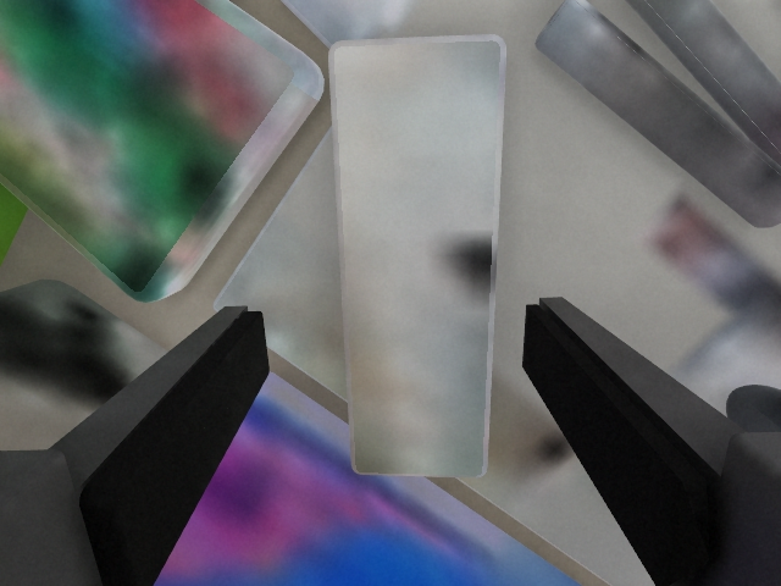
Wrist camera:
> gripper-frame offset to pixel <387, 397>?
Left 0.001 m, down 0.026 m, forward 0.024 m.
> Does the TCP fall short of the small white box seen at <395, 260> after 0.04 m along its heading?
No.
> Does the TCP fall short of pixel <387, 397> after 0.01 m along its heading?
Yes.
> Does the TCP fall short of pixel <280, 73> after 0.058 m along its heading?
No.
